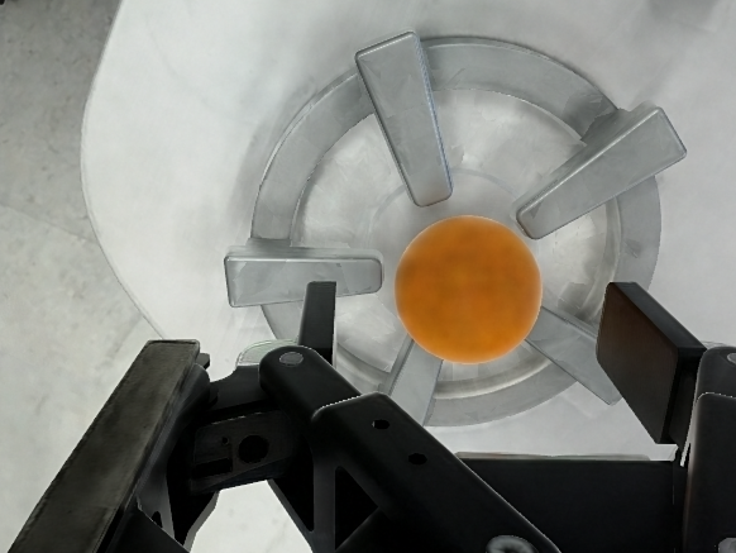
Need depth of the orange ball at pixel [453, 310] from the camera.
~17.6cm

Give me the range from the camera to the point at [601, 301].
~22.5cm

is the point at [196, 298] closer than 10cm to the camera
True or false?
false

